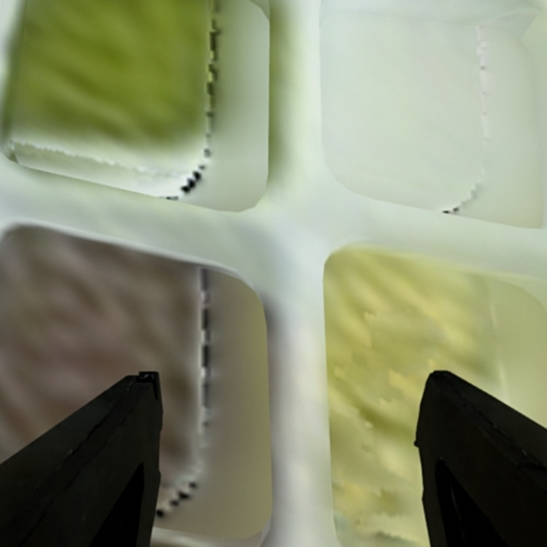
Relative to the camera, the surface at (x=156, y=76) sits at a depth of 138 millimeters.
From where the picture was taken, the surface at (x=229, y=232) is about 115 millimeters away.
The surface at (x=156, y=76) and the surface at (x=206, y=480) sit about 105 millimeters from each other.
Straight-line distance, the surface at (x=210, y=290) to the surface at (x=385, y=255): 44 millimeters.
The z-distance from the camera to the surface at (x=390, y=352) is 120 millimeters.
